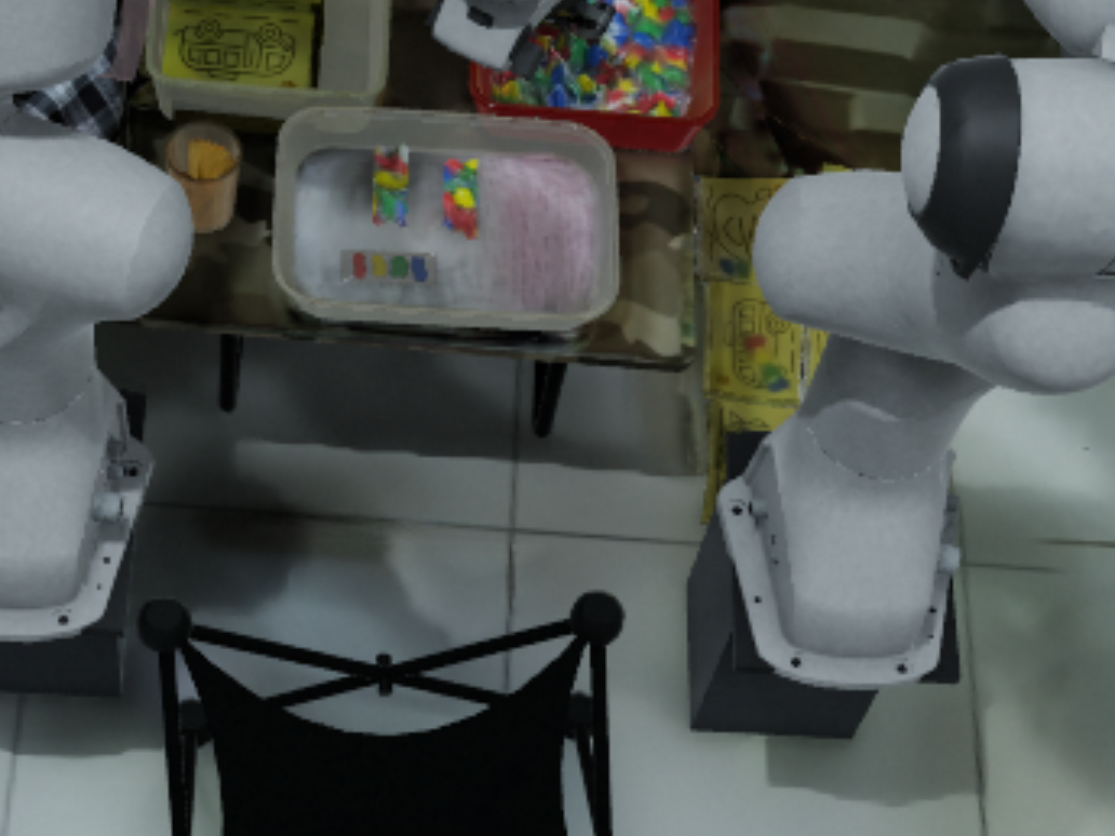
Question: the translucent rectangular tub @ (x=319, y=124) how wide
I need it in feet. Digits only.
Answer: 0.9

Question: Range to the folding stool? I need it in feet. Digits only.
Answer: 6.0

